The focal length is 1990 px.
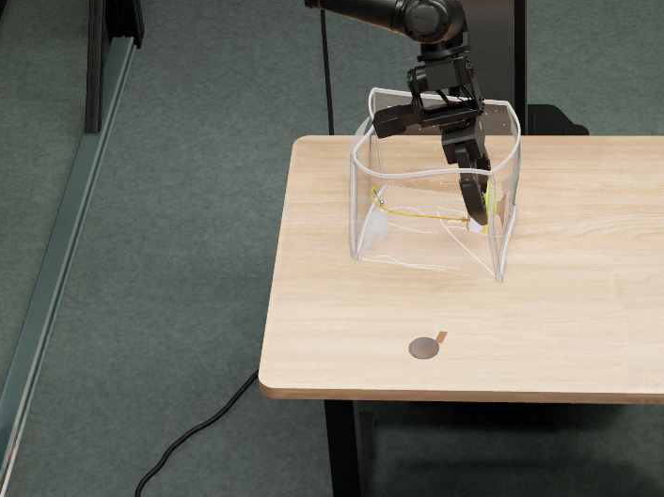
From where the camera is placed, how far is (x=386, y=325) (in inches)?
121.62

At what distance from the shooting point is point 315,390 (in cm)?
300.2

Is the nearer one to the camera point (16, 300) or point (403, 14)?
point (403, 14)

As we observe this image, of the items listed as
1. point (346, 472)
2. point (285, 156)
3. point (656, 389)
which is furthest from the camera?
point (285, 156)

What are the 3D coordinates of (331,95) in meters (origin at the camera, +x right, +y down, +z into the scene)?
(-0.001, -0.358, 4.641)

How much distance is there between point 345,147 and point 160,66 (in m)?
1.44

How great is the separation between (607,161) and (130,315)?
1.22 m

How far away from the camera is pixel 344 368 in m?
3.02

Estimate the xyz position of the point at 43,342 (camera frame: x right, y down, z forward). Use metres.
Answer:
(-0.588, 0.192, 4.056)

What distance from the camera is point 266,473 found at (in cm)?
378.4

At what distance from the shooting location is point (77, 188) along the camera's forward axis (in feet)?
14.42

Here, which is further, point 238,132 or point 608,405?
point 238,132

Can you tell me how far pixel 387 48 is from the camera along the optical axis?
15.626ft

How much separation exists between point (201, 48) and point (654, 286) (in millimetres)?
1960

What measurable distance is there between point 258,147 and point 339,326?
1473mm

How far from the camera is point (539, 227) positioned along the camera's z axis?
3234 millimetres

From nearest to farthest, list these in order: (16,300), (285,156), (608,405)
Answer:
(608,405) < (16,300) < (285,156)

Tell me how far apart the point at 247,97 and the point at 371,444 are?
1.14 m

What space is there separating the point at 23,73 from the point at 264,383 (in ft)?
6.50

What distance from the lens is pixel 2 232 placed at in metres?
4.35

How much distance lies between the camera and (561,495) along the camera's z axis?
3.70 meters

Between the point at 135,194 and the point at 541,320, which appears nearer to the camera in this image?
the point at 541,320

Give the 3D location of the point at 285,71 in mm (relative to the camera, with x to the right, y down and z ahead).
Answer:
(-111, -420, 4719)
